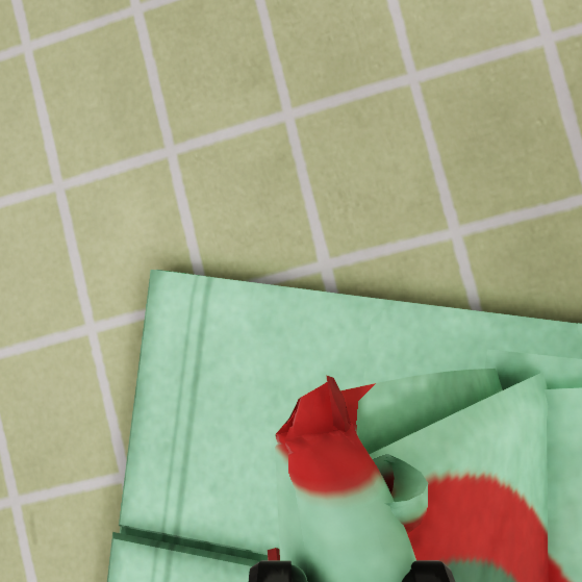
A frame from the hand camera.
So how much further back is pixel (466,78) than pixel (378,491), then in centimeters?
14.4 cm

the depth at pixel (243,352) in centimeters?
25.8 cm

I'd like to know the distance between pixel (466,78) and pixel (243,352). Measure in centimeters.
10.3 cm

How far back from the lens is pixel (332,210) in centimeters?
26.2 cm

